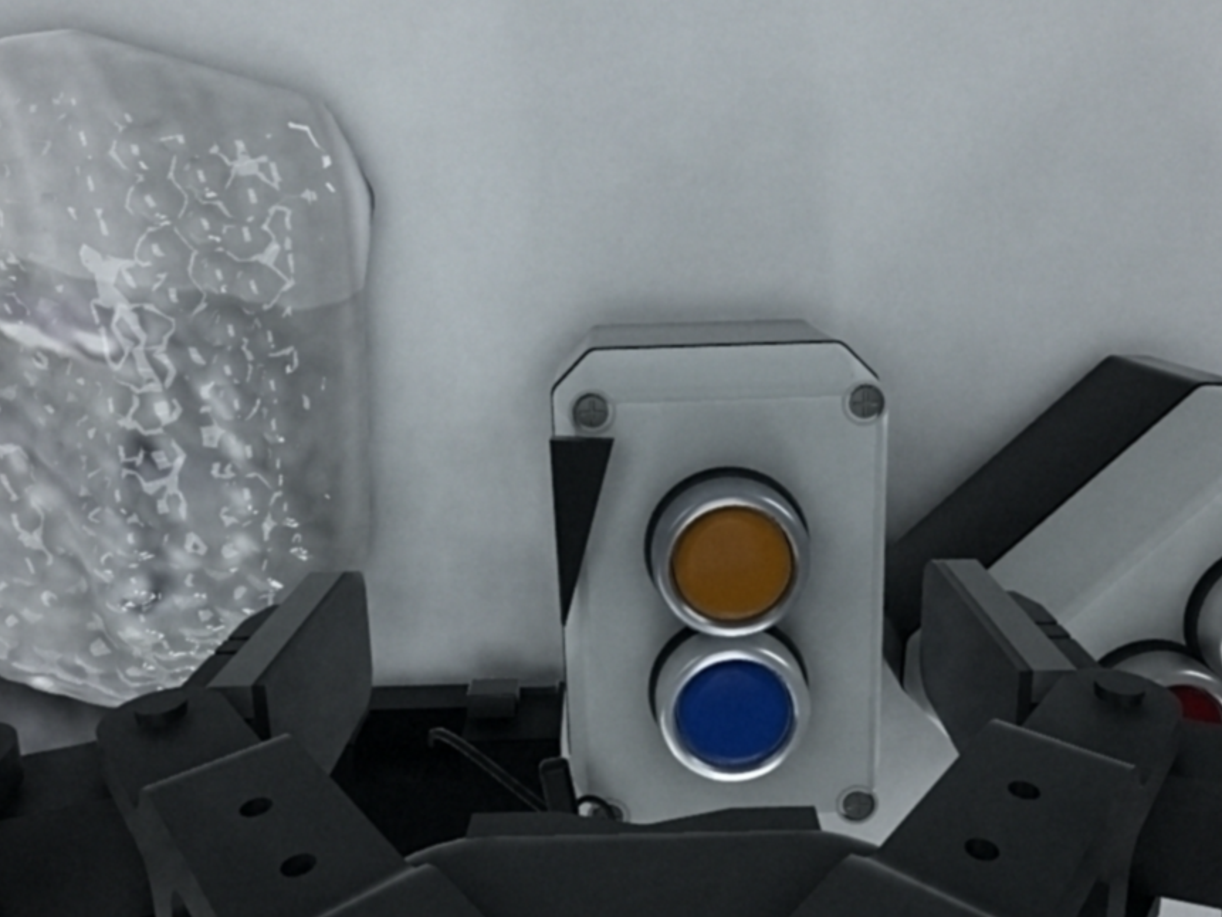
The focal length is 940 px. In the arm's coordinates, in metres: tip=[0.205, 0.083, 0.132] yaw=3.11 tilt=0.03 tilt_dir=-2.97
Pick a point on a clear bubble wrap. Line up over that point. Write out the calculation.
Clear bubble wrap: at (195, 253)
Going straight down, the gripper lands at: (641, 535)
Offset right in the picture ≈ -0.100 m
Offset up in the picture ≈ 0.054 m
Picture right, in the arm's axes = (cos(yaw), sin(yaw)) = (cos(3.11), sin(3.11)) = (-1.000, 0.032)
Picture up, in the arm's axes = (-sin(yaw), cos(yaw)) = (-0.032, -1.000)
Move = offset right × picture right + offset up × picture up = -0.100 × (-1.000, 0.032) + 0.054 × (-0.032, -1.000) = (0.098, -0.057) m
New position = tip + move = (0.205, 0.083) + (0.098, -0.057) = (0.303, 0.026) m
Distance to move = √(0.098² + (-0.057)²) = 0.113 m
Lined up already (within 0.02 m)? 0.113 ≥ 0.02, so no
